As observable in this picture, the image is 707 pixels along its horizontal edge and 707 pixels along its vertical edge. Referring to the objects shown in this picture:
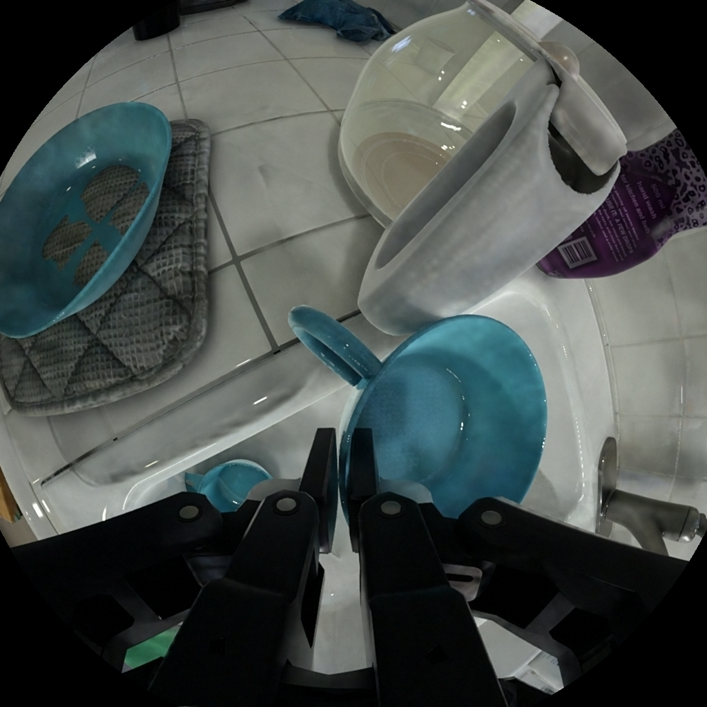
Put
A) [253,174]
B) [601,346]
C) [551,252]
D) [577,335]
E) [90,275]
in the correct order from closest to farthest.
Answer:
[90,275], [253,174], [551,252], [577,335], [601,346]

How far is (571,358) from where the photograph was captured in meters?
0.22

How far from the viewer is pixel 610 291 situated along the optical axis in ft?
0.73

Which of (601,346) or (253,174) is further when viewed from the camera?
(601,346)

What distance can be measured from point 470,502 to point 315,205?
0.622 feet

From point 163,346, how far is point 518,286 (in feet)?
0.87

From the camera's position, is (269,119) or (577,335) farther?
(577,335)

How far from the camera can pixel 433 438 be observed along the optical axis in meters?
0.14

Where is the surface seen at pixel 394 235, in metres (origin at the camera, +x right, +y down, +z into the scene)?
(0.020, -0.056, 0.120)

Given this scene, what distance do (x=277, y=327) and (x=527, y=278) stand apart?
0.21 metres

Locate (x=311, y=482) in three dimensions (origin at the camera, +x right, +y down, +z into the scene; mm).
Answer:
(-10, 30, 57)

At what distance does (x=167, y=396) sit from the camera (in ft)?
0.40

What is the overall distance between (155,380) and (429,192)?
0.500ft

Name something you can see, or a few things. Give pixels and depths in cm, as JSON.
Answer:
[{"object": "glass coffee pot", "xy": [476, 174], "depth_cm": 5.1}, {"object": "faucet", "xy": [622, 502], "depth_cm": 21.6}, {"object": "blue bowl", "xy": [53, 297], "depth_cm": 8.8}]

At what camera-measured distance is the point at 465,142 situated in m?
0.07

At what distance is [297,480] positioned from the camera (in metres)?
0.06

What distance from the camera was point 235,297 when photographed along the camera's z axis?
5.31 inches

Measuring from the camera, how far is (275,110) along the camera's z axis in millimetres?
147
